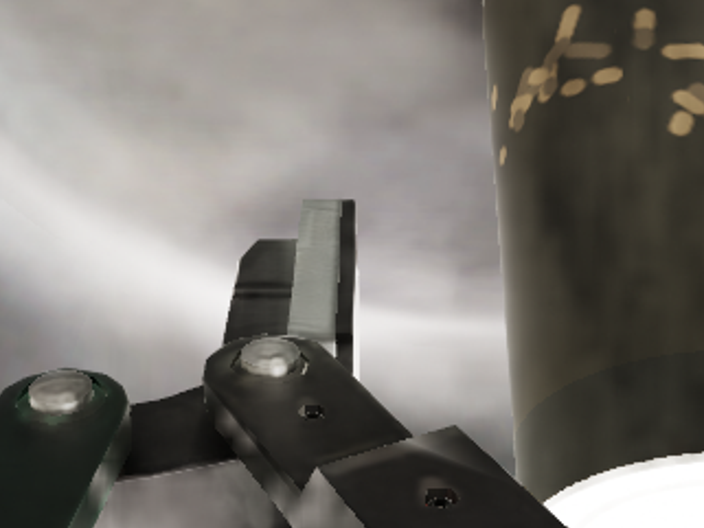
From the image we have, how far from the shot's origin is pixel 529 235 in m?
0.165

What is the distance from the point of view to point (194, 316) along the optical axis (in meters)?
0.265

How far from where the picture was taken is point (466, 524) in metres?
0.092

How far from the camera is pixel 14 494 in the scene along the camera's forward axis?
102 mm

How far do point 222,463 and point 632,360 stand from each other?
5.1 centimetres

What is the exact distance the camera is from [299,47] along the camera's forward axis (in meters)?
0.216

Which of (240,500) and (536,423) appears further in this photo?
(536,423)

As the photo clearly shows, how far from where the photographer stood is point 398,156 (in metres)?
0.239

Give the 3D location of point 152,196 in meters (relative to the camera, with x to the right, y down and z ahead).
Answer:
(-0.037, -0.013, 0.249)

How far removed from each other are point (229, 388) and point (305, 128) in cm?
12.2

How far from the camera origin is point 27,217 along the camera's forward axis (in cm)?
24.1

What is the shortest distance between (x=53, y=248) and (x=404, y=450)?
0.521 ft

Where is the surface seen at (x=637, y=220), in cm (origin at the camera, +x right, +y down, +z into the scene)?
(3.3, -0.5, 15.4)

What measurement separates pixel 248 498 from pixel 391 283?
0.157m

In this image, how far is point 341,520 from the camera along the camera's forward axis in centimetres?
9.6

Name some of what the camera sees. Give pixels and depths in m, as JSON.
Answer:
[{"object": "small black spice jar", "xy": [652, 128], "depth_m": 0.161}]

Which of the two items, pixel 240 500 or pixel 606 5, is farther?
pixel 606 5

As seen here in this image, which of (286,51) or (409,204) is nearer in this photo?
(286,51)
